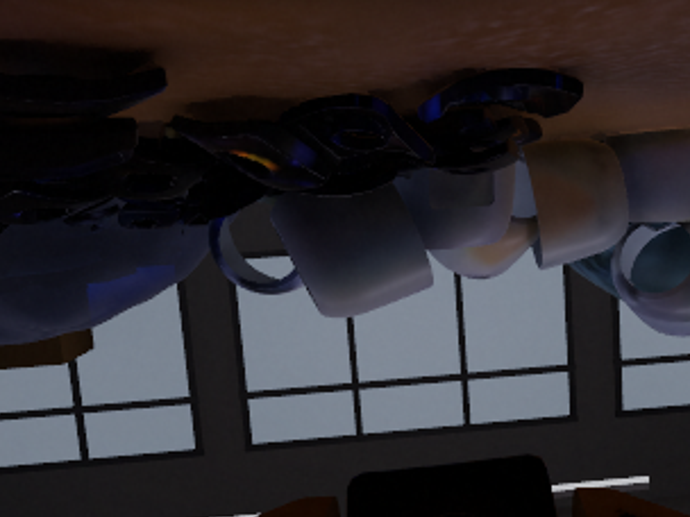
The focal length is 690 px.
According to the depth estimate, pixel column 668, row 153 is 12.6 in from the camera.
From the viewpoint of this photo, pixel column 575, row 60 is 4.7 in away.
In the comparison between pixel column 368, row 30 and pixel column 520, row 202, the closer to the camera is pixel column 368, row 30.
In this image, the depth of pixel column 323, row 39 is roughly 3.8 in.
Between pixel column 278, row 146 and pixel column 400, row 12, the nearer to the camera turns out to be pixel column 400, row 12.
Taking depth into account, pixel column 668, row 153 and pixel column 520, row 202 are 3.4 in apart.
